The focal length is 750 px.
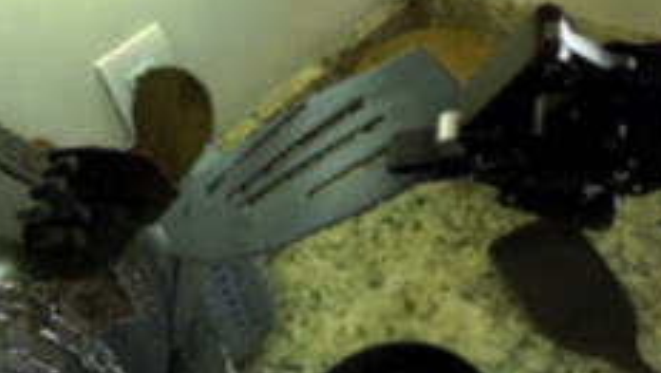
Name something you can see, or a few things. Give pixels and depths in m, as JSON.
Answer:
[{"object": "black spatula", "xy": [602, 314], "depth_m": 0.649}, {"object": "slotted turner", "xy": [283, 223], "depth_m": 0.367}, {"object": "pasta fork", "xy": [75, 249], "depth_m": 0.485}]

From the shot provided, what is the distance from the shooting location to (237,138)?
0.761m

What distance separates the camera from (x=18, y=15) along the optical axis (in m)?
0.567

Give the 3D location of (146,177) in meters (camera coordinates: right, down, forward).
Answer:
(-0.118, -0.005, 0.494)

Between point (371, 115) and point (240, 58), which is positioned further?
point (240, 58)

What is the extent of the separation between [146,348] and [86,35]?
0.257 meters

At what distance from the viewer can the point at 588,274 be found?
676mm

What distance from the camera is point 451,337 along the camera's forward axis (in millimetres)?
662

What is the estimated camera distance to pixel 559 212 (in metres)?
0.347

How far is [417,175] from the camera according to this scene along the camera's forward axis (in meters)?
0.343

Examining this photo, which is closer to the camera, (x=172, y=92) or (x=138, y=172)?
(x=138, y=172)

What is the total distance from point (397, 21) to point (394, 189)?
0.595 metres

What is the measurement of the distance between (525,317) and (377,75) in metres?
0.356

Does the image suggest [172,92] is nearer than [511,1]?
Yes

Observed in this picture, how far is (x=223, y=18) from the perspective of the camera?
0.720m

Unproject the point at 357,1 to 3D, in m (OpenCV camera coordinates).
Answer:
(0.033, -0.210, 0.868)

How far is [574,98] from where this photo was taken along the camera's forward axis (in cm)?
29.0

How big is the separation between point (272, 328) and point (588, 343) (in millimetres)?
289
